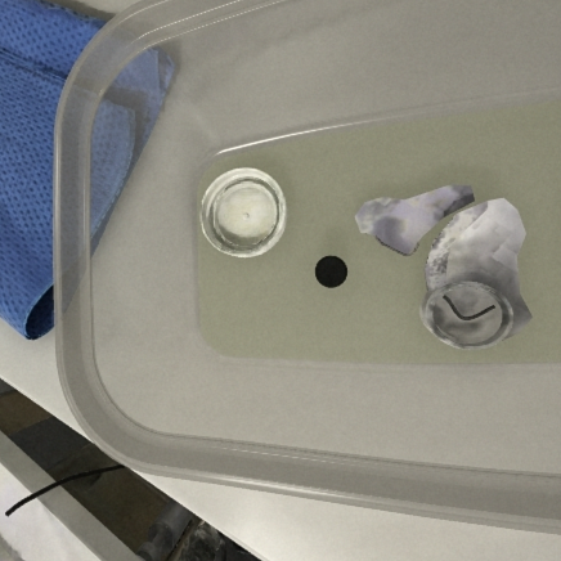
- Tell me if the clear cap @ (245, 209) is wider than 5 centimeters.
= No.
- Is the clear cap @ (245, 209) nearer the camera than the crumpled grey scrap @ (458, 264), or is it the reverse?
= crumpled grey scrap
